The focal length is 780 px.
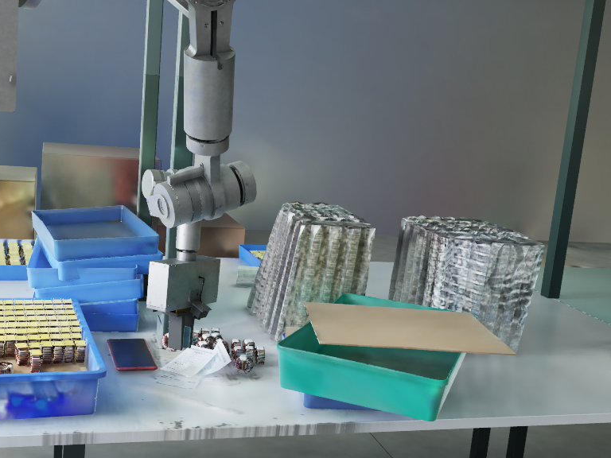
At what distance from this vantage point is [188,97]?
3.332 ft

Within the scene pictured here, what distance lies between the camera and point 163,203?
109.1 centimetres

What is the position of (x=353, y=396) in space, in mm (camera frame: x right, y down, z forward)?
(78, 273, 1279)

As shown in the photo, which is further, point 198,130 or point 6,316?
point 6,316

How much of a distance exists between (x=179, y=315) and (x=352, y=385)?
329mm

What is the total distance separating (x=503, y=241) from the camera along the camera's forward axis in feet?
5.72

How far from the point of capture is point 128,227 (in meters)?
1.90

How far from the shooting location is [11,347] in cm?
132.1

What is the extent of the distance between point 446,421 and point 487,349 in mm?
144

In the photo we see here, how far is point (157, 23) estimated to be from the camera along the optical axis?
73.42 inches

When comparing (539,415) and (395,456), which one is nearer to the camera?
(539,415)

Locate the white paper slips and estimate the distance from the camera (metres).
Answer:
(207, 359), 1.489 metres

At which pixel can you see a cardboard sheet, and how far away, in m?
(363,325), 1.457 m

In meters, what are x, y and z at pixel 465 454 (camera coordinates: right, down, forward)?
(0.595, 0.839, 2.936)

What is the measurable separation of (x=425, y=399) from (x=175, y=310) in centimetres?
46.0

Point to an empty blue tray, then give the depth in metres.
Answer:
[65,232], 1.815 metres

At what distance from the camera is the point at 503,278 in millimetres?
1730

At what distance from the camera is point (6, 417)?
118.9cm

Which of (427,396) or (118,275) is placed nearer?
(427,396)

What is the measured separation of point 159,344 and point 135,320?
0.295ft
